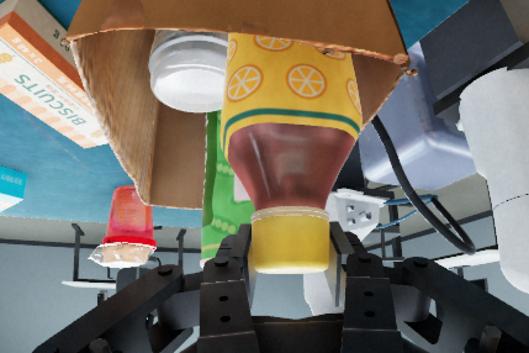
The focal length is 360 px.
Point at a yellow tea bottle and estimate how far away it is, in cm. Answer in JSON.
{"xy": [316, 130], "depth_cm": 12.7}
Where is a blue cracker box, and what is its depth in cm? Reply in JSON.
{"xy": [4, 188], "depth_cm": 52.0}
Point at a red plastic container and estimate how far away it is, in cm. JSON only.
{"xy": [128, 200], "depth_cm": 66.5}
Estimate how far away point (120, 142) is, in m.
0.195
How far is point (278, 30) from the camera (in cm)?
11.3
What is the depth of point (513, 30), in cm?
28.5
